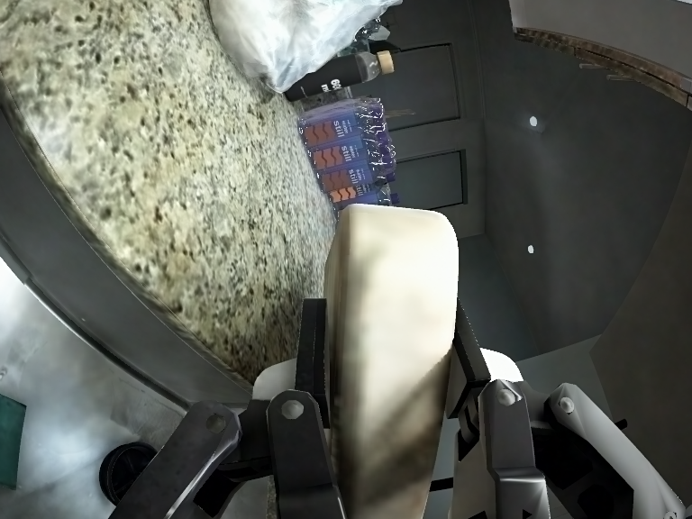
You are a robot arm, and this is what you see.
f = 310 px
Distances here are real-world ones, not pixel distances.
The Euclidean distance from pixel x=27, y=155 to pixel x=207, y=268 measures 6.6 inches.
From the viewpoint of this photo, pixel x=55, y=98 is 3.8 inches away.
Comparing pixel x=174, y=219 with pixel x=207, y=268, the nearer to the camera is pixel x=174, y=219.
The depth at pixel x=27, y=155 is 3.6 inches.
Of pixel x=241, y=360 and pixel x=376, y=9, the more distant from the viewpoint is pixel x=376, y=9.
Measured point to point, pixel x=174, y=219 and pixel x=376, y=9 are 15.5 inches apart.
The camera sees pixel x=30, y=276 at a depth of 6.5 inches.
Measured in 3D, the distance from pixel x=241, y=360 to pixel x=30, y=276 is 8.6 inches.
